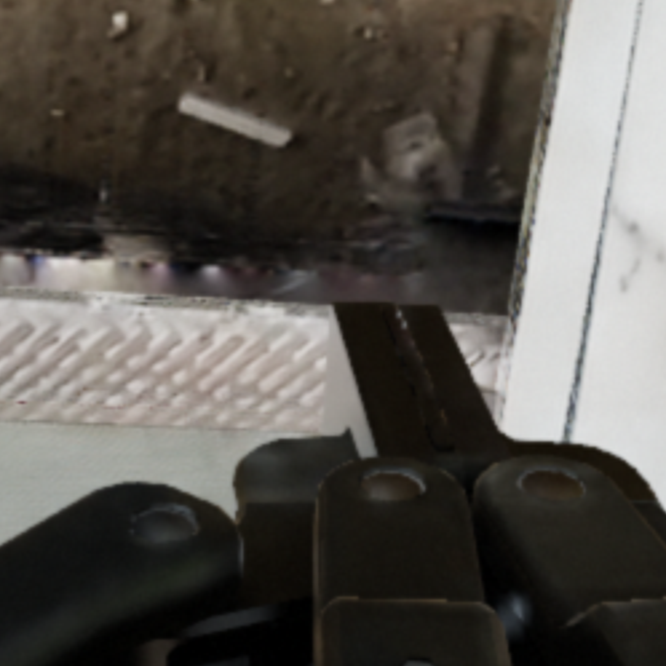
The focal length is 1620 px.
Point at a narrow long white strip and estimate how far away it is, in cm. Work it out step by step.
Location: (565, 169)
Edges: (529, 170), (606, 183)
Apparent size = sqrt((606 - 529)^2 + (183 - 170)^2) = 78 px
Physical size ≈ 2.2 cm
Depth = focal length * physical size / apparent size = 1620 * 2.2 / 78 = 45.7 cm
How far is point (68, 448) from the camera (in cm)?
38.9
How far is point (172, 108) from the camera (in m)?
1.369
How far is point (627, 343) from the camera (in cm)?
47.5
